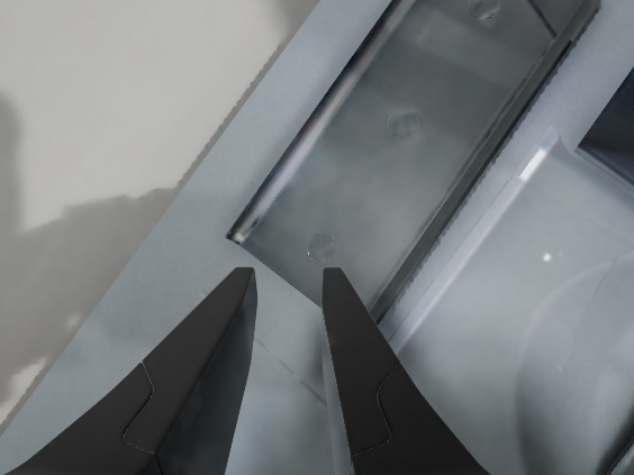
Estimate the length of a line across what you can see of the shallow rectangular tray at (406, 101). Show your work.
Real span ≈ 6.8 cm
Edge pixels: (344, 68), (486, 166)
Apparent span = √((486 - 344)² + (166 - 68)²) = 173 px
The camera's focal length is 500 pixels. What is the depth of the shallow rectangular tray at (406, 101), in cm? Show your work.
Depth = focal length × real span / apparent span = 500 × 6.8 / 173 = 19.7 cm
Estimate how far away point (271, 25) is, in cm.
21.2
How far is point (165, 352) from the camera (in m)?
0.082
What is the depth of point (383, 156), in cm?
19.4
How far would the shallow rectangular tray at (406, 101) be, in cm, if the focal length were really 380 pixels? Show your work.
Depth = focal length × real span / apparent span = 380 × 6.8 / 173 = 14.9 cm
